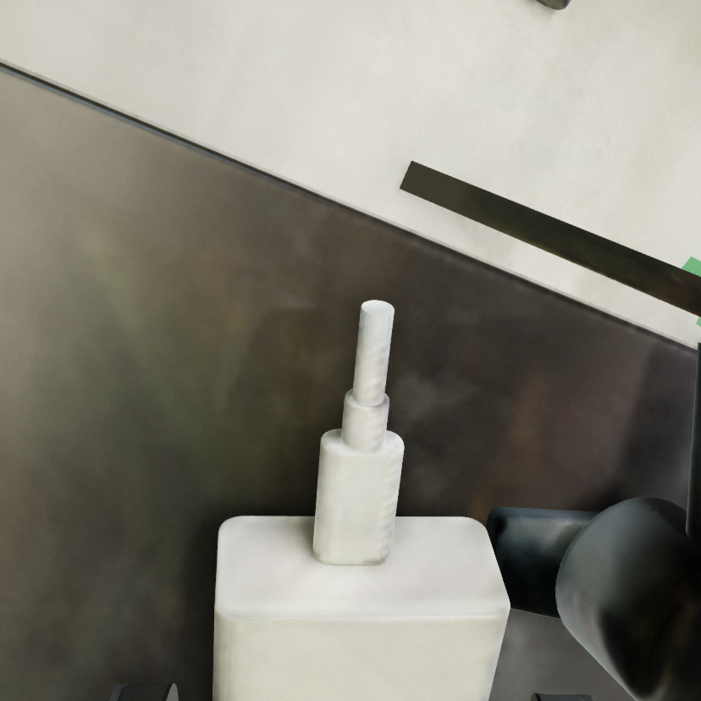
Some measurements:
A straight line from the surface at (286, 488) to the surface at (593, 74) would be 93.5 centimeters long.
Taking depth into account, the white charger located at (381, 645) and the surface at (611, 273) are 73.8 centimeters apart.
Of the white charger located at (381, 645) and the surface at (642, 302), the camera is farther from the surface at (642, 302).
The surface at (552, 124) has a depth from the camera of 98.6 centimeters.
